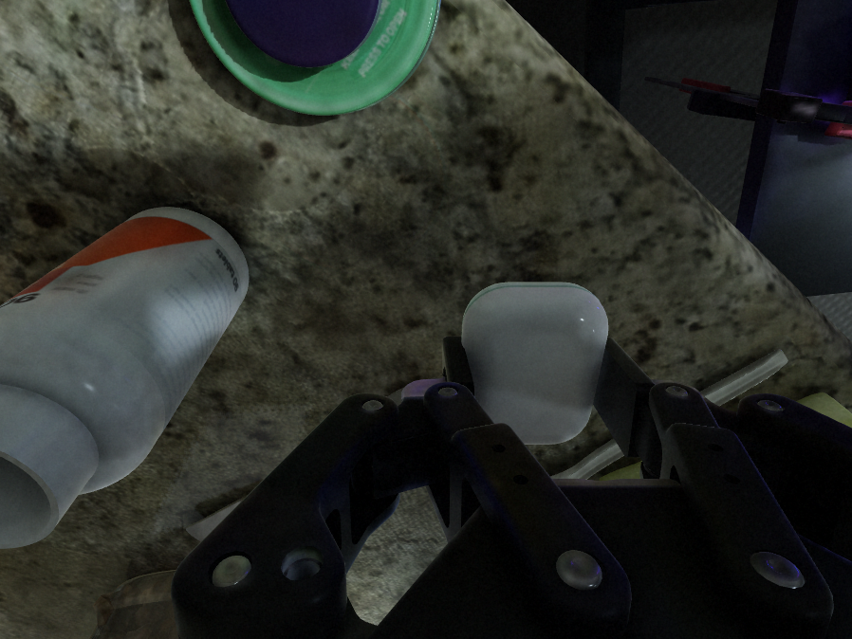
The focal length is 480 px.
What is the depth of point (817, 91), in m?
0.38
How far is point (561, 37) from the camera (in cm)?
102.6
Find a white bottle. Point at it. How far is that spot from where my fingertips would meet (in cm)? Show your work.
Where the fingertips would meet: pixel (523, 361), depth ~ 16.5 cm
White bottle: pixel (83, 398), depth ~ 10.4 cm
Ahead = object depth - fingertip depth = 10.4 - 16.5 = -6.1 cm
Right of the fingertips ~ -10.9 cm
Down from the fingertips ~ -0.3 cm
Total distance = sqrt(ahead**2 + right**2 + down**2) = sqrt((-6.1)**2 + (-10.9)**2 + (-0.3)**2) = 12.5 cm
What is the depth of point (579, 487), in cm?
8.7
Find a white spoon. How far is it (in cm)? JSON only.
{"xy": [725, 390], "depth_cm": 21.8}
